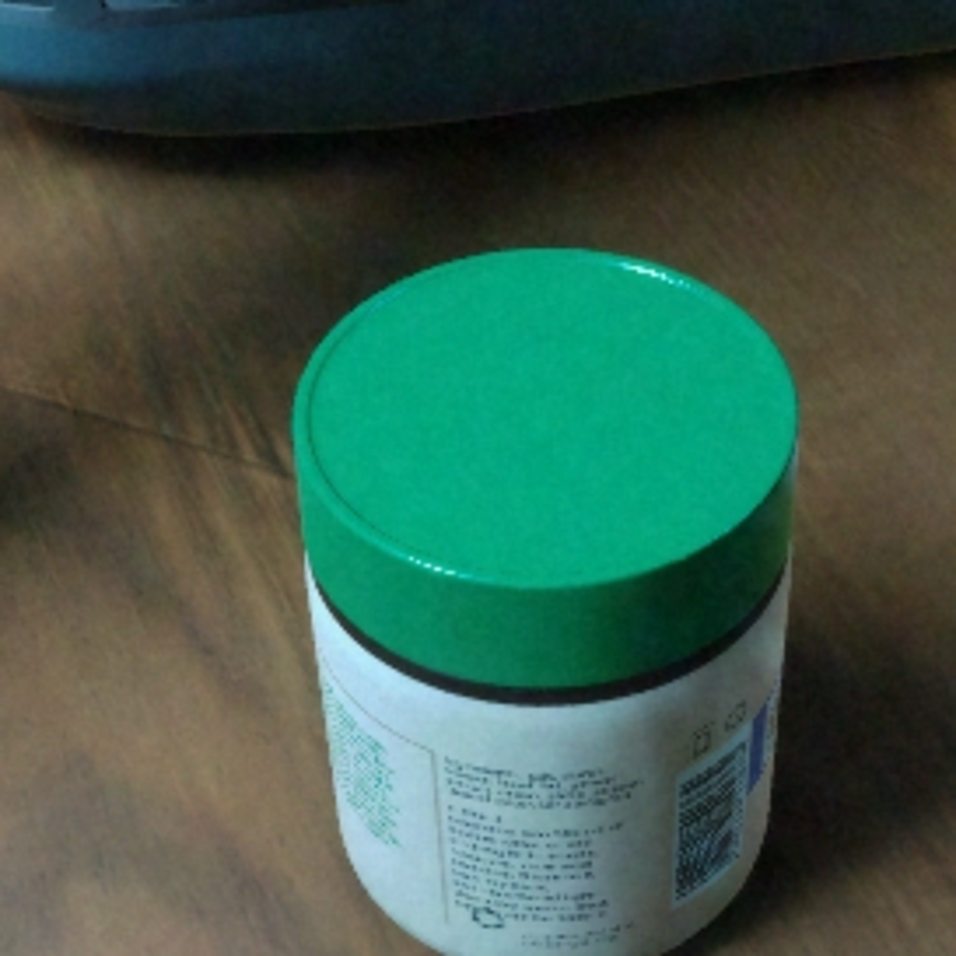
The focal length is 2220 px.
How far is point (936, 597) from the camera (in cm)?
37.8
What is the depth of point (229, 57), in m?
0.433
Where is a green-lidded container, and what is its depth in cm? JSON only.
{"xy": [635, 821], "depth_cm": 29.7}
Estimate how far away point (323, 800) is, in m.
0.352
